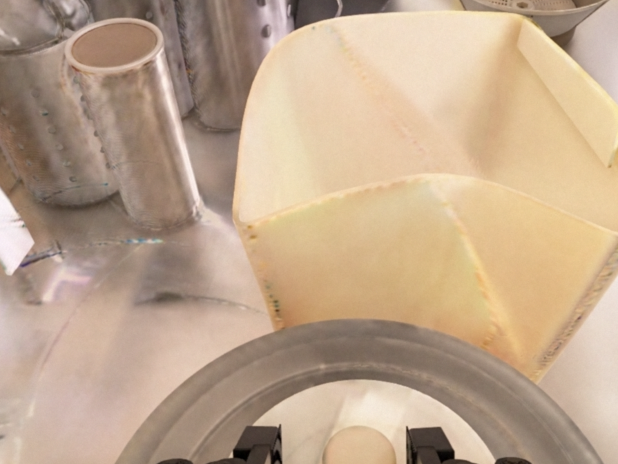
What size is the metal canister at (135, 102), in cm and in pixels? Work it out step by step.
True size ≈ 15.3 cm
Edges: (103, 20), (183, 221)
Size in pixels = √((183 - 103)² + (221 - 20)²) = 216 px
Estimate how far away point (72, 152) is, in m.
0.49
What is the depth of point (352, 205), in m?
0.26
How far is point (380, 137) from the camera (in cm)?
38.6
